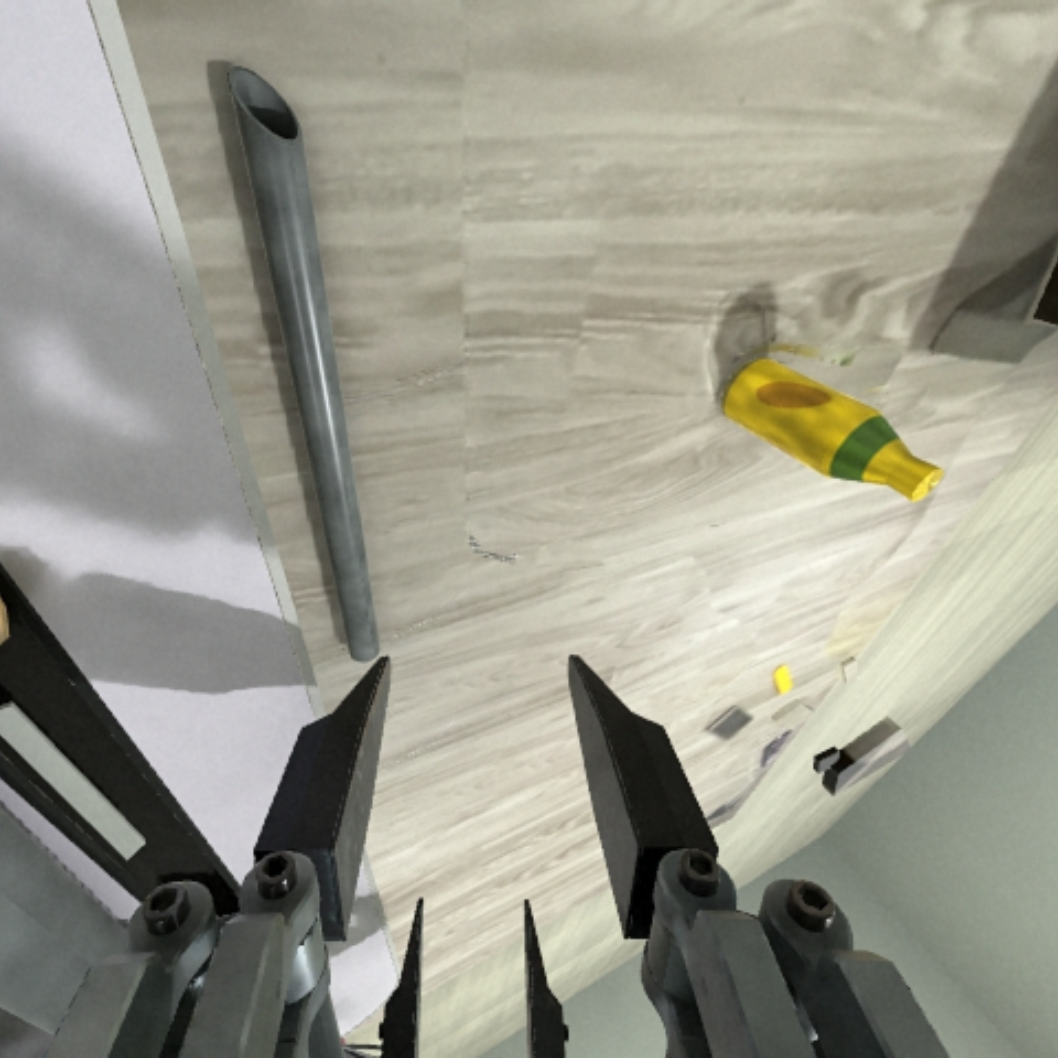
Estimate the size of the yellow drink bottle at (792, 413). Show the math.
True size ≈ 14.3 cm
Edge pixels: (727, 381), (892, 463)
Apparent size = √((892 − 727)² + (463 − 381)²) = 184 px
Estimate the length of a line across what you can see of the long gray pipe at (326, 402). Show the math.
True size ≈ 36.7 cm
Edge pixels: (258, 75), (379, 650)
Apparent size = √((379 − 258)² + (650 − 75)²) = 588 px
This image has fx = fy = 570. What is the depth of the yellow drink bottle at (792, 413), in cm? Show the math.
Distance = focal length × true size ÷ apparent size = 570 × 14.3 ÷ 184 = 44.3 cm
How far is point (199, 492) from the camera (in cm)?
9.1
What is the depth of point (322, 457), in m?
0.344
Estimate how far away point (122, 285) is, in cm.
7.1
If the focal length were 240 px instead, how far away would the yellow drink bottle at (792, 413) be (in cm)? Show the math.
Distance = focal length × true size ÷ apparent size = 240 × 14.3 ÷ 184 = 18.7 cm
